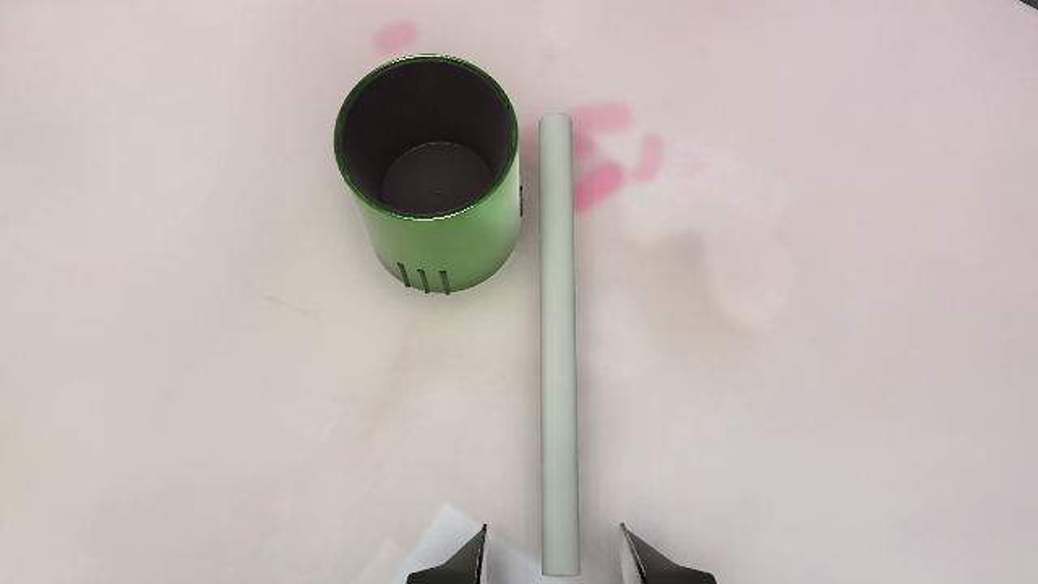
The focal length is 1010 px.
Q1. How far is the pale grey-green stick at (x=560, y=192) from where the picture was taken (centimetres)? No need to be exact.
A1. 23 centimetres.

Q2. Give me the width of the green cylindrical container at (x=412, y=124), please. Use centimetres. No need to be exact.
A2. 3 centimetres.

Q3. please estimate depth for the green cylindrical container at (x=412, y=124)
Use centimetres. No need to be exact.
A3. 22 centimetres.

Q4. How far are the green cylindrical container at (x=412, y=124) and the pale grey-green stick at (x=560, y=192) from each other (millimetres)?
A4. 37 millimetres.

